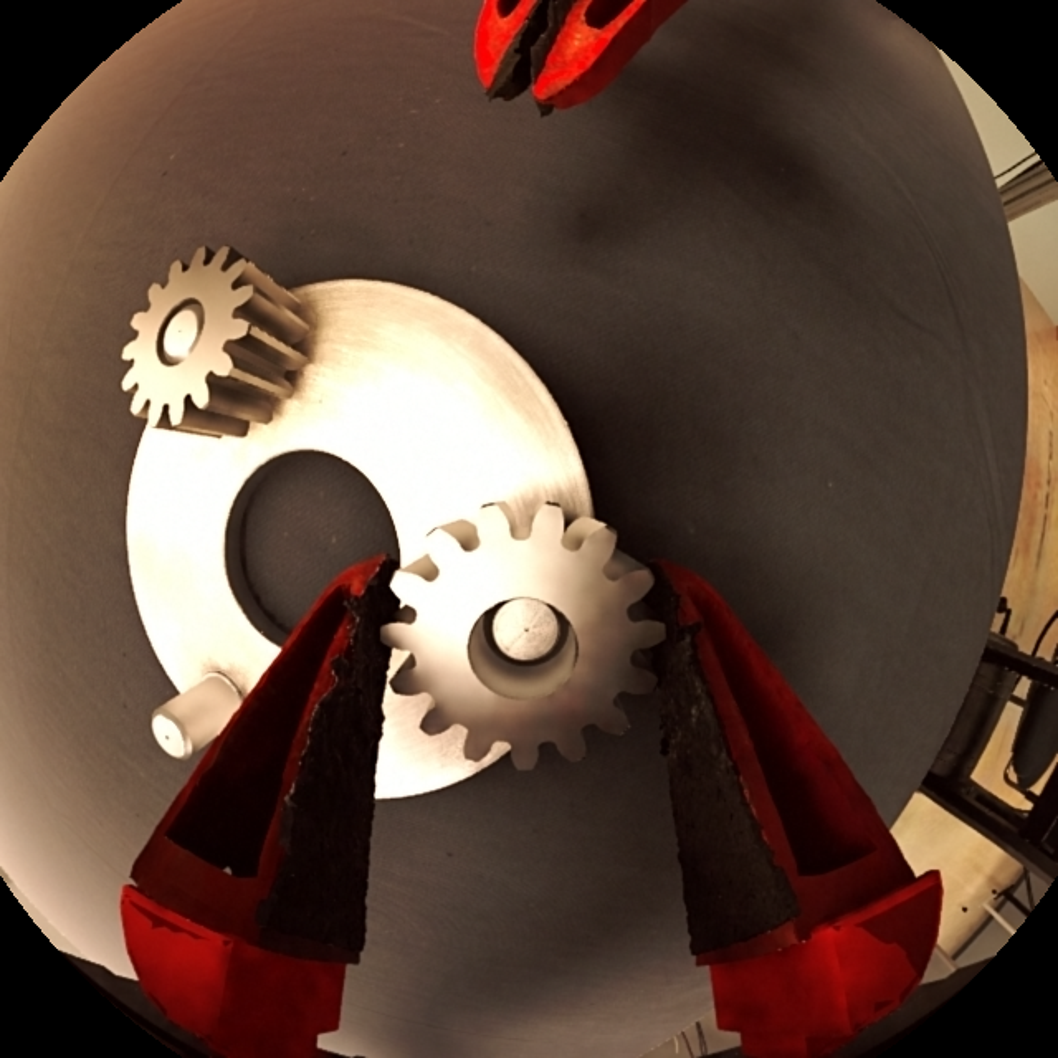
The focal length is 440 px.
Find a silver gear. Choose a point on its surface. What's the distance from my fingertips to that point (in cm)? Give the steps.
Where the fingertips would meet: at (524, 590), depth ≈ 7.9 cm
Silver gear: at (443, 576), depth ≈ 5.9 cm
Ahead = object depth − fingertip depth = 5.9 − 7.9 = -2.0 cm
Right of the fingertips ≈ -1.1 cm
Down from the fingertips ≈ -0.5 cm
Total distance = √(ahead² + right² + down²) = √((-2.0)² + (-1.1)² + (-0.5)²) = 2.3 cm
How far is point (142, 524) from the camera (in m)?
0.09
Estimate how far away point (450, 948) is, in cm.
11.4
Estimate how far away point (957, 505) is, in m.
0.10
